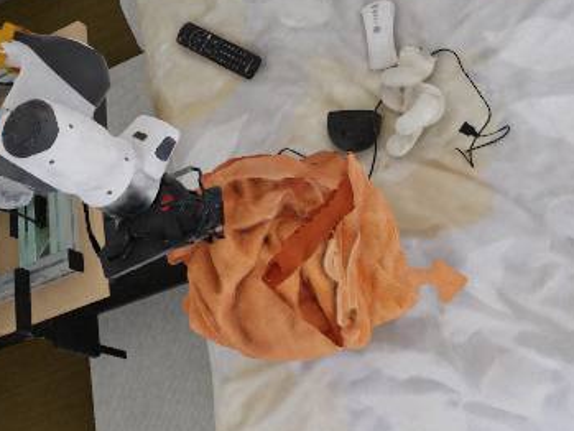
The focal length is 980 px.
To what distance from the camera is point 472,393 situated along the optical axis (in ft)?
4.865

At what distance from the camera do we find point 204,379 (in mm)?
2549

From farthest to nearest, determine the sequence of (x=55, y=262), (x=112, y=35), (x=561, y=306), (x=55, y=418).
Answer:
1. (x=112, y=35)
2. (x=55, y=418)
3. (x=55, y=262)
4. (x=561, y=306)

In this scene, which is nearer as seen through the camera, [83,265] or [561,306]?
[561,306]

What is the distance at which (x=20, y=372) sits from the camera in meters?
2.862

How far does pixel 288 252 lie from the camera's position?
1466 mm

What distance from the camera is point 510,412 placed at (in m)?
1.440

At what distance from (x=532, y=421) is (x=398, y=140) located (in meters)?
0.513

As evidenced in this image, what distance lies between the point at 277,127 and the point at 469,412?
658 millimetres

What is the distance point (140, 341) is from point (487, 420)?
140.8 cm

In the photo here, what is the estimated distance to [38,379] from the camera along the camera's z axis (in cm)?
282.2

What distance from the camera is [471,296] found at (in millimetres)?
1541

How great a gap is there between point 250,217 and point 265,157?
0.366 feet

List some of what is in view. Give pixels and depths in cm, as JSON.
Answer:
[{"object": "orange cloth", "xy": [245, 308], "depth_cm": 137.7}, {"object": "black tv remote", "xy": [224, 50], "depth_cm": 192.4}, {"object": "cream plush toy", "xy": [411, 63], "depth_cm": 167.6}]

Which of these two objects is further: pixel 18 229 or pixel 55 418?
pixel 55 418

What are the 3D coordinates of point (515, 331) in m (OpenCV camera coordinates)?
(0.349, 0.177, 1.481)

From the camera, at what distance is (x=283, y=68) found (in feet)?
6.123

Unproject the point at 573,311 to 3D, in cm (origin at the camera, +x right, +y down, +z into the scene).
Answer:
(42.8, 14.4, 144.5)
